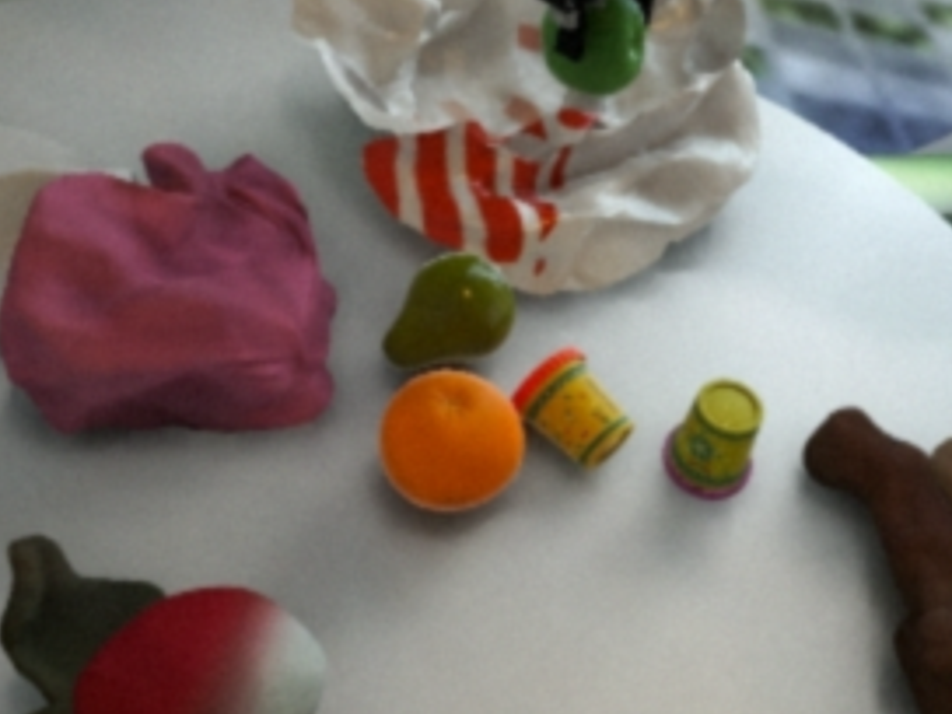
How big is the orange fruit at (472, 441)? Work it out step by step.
Physical span ≈ 7.2 cm
Edges: (378, 441), (525, 441)
Span in the image = 525 - 378 = 147 px
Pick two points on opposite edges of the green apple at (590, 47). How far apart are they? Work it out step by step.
Physical span ≈ 7.9 cm
Edges: (546, 62), (646, 30)
Span in the image = √((646 - 546)² + (62 - 30)²) = 105 px
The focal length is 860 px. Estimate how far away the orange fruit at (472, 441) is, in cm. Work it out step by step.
Depth = focal length · physical span / span in the image = 860 · 7.2 / 147 = 42.1 cm
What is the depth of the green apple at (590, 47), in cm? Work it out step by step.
Depth = focal length · physical span / span in the image = 860 · 7.9 / 105 = 64.7 cm
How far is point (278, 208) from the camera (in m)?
0.531
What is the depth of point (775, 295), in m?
0.610
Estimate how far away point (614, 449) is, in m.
0.488
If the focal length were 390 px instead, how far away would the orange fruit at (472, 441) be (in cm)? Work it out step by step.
Depth = focal length · physical span / span in the image = 390 · 7.2 / 147 = 19.1 cm
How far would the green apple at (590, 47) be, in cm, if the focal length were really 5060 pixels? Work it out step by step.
Depth = focal length · physical span / span in the image = 5060 · 7.9 / 105 = 380.7 cm
